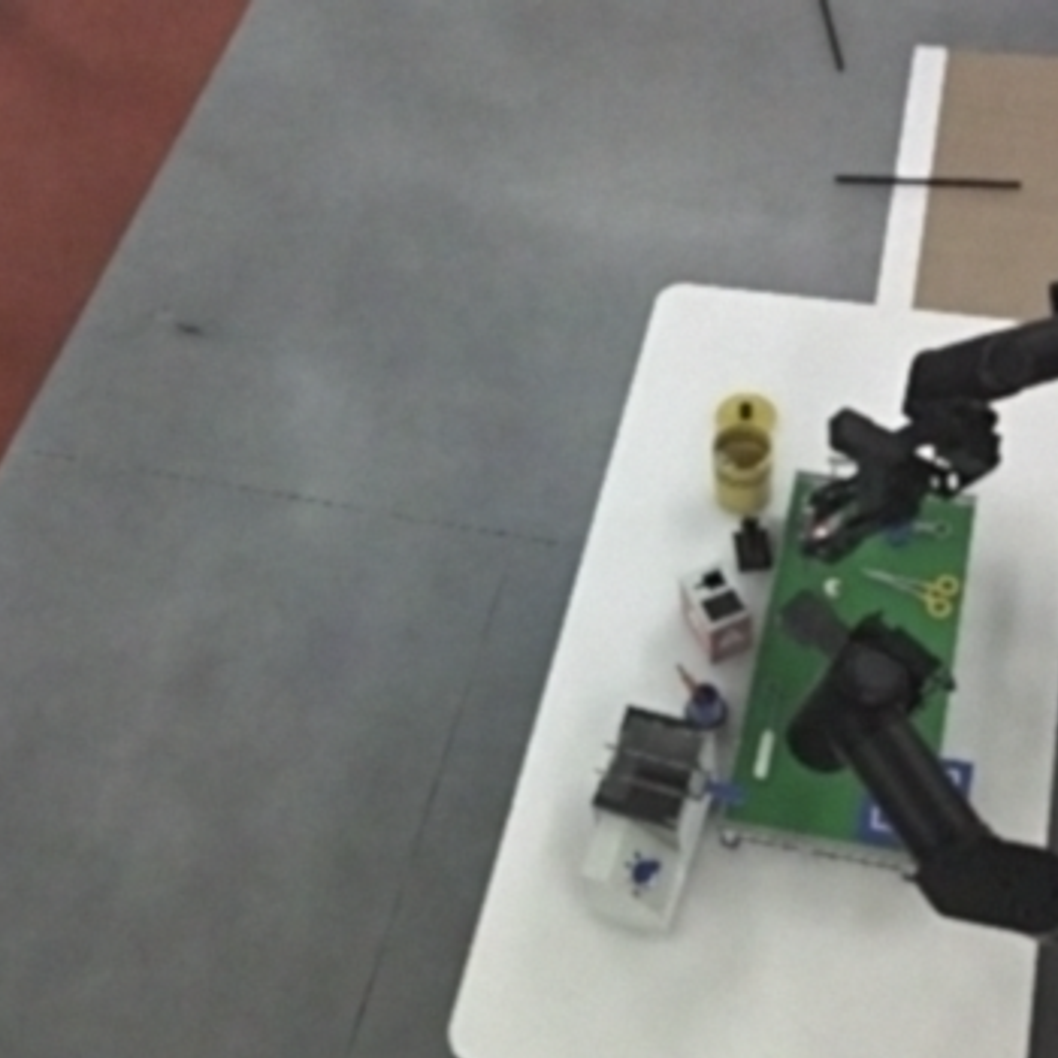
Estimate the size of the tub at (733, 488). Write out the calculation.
Physical size ≈ 13.1 cm
Edge pixels: (742, 420), (742, 516)
Size in pixels = 516 − 420 = 96 px
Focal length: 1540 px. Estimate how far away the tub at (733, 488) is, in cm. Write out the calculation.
Distance = focal length × physical size ÷ size in pixels = 1540 × 13.1 ÷ 96 = 210.1 cm
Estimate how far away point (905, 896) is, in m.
1.805
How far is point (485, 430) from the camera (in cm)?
325.2
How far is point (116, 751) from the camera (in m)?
2.931
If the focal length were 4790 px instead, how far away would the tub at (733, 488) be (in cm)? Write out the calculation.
Distance = focal length × physical size ÷ size in pixels = 4790 × 13.1 ÷ 96 = 653.6 cm
